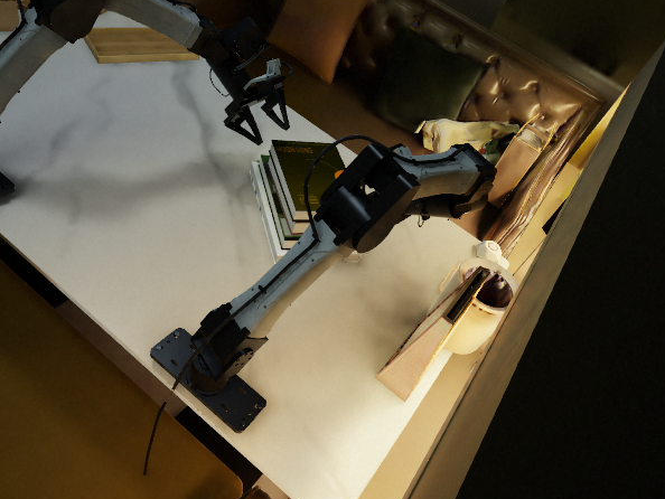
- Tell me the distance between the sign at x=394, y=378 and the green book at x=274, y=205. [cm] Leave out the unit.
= 43.2
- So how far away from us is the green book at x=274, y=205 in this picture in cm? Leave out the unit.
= 111.4
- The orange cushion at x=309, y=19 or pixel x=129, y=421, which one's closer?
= pixel x=129, y=421
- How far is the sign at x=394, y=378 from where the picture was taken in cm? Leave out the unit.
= 94.7
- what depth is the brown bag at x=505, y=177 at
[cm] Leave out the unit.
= 192.5
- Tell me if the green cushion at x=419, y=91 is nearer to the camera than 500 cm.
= yes
